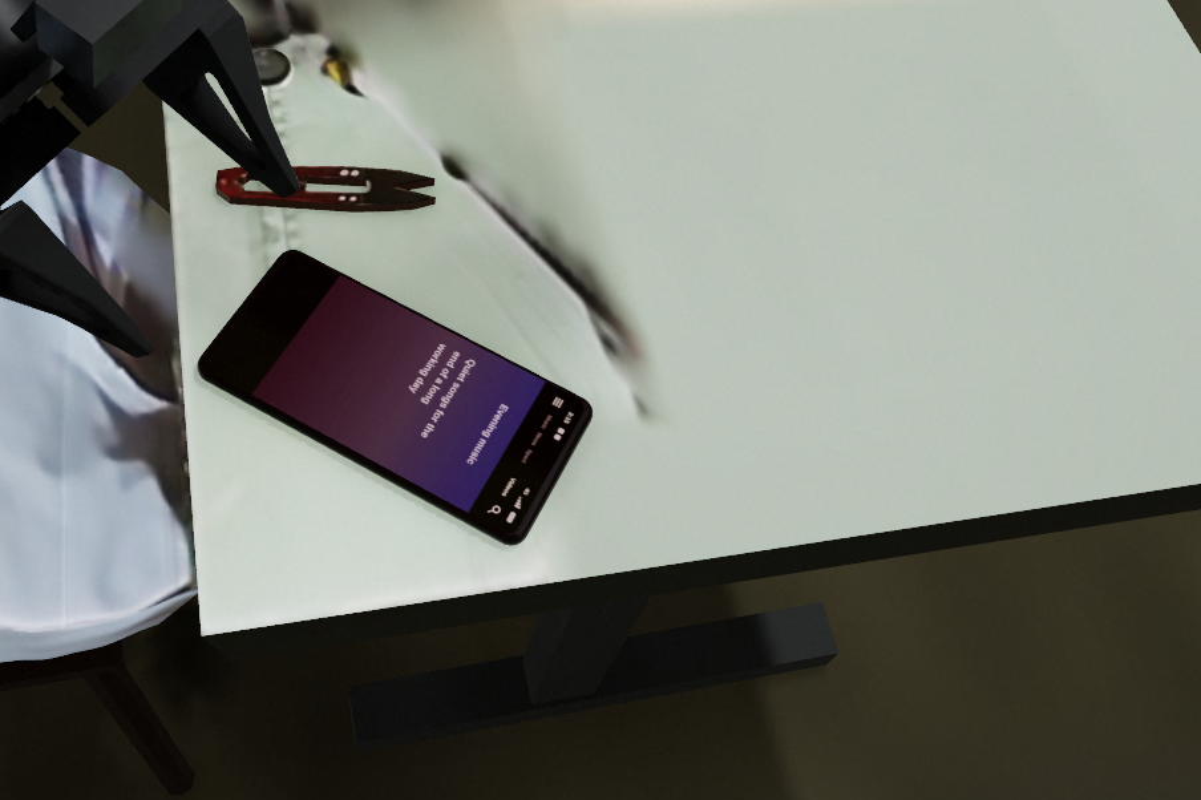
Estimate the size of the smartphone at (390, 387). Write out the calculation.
Actual size ≈ 16.0 cm
Endpoints: (240, 305), (558, 479)
Size in pixels = sqrt((558 - 240)^2 + (479 - 305)^2) = 362 px
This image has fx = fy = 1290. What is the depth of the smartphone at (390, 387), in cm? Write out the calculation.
Distance = focal length * actual size / size in pixels = 1290 * 16.0 / 362 = 57.0 cm
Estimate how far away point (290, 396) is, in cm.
55.1
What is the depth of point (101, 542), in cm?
69.4
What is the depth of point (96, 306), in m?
0.460
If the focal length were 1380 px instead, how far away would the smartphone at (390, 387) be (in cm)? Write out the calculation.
Distance = focal length * actual size / size in pixels = 1380 * 16.0 / 362 = 61.0 cm
